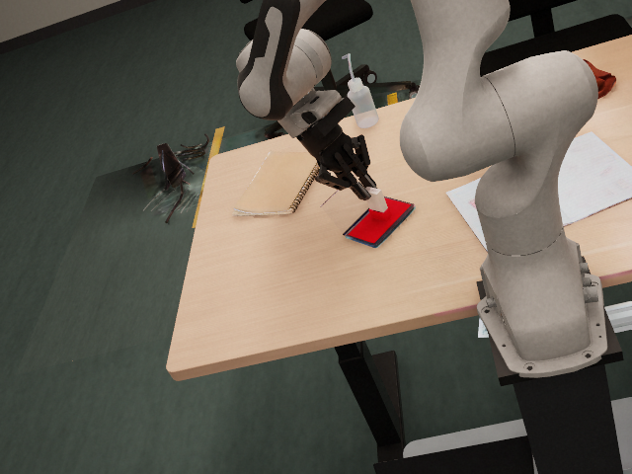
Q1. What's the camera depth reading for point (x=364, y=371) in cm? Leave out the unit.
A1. 180

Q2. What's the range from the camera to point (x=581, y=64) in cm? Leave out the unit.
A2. 95

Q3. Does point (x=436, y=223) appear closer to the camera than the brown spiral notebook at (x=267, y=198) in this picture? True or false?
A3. True.

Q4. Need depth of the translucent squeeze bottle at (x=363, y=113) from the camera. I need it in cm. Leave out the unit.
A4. 174

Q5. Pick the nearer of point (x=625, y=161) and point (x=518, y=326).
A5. point (x=518, y=326)

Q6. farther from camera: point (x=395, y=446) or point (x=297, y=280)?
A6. point (x=395, y=446)

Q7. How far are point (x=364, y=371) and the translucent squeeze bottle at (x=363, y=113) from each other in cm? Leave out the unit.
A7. 59

